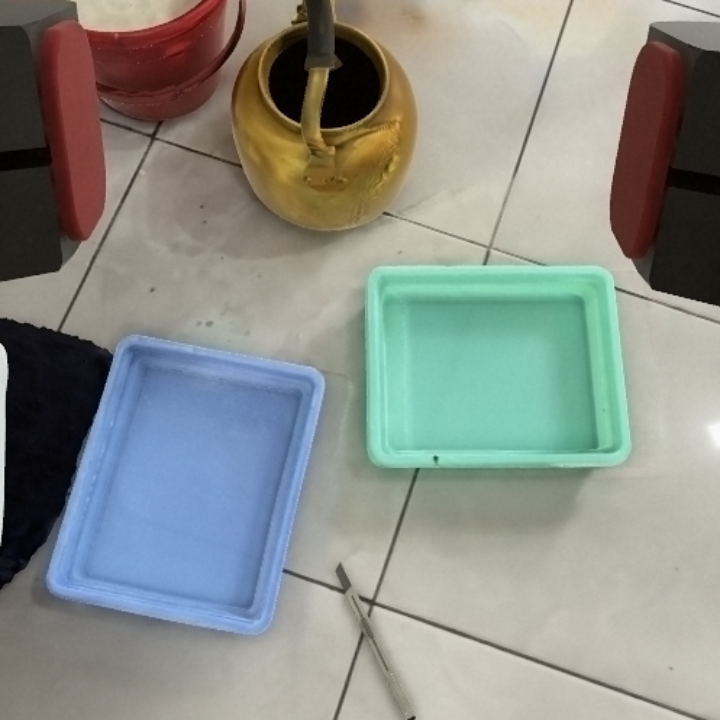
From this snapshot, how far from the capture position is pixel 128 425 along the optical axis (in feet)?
2.814

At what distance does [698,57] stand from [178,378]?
0.794m

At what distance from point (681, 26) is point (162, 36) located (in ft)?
2.428

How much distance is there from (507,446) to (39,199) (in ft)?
2.530

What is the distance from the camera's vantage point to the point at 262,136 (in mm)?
826

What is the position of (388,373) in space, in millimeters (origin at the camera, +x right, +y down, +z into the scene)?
(31, 14, 887)

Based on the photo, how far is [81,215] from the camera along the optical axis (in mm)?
141

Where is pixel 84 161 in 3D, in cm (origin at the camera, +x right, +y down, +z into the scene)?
(-4.8, -3.4, 14.4)

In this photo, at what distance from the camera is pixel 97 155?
0.155 m

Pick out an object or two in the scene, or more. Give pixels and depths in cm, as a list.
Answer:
- gold kettle [317,112]: 73.7 cm
- red bucket [173,70]: 88.3 cm
- blue tray [210,504]: 83.5 cm
- silver craft knife [396,684]: 78.2 cm
- green tray [488,336]: 90.5 cm

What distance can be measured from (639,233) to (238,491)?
2.424 ft

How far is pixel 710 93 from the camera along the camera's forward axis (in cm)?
12.3

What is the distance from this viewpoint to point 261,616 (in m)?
0.770

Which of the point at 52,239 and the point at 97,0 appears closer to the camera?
the point at 52,239

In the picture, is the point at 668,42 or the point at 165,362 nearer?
the point at 668,42

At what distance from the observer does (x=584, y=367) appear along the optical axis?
89.8 cm

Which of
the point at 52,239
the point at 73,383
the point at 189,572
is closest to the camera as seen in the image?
the point at 52,239

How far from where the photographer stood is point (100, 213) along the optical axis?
0.156m
